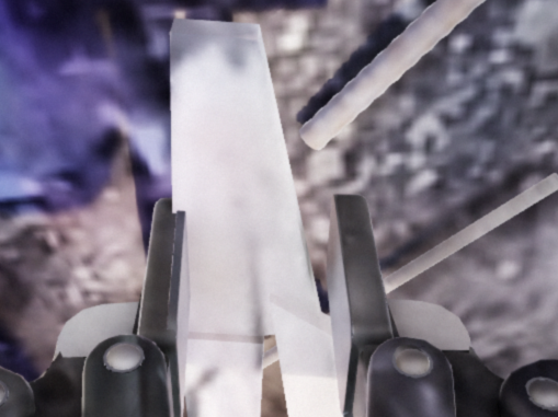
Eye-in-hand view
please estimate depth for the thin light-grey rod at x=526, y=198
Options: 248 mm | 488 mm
248 mm
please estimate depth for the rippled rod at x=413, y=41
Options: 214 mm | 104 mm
214 mm
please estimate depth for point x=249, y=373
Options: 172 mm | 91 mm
172 mm
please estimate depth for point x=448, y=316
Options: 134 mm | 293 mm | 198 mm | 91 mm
134 mm
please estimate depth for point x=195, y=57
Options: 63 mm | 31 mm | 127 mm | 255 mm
127 mm
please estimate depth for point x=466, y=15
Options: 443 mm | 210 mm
210 mm
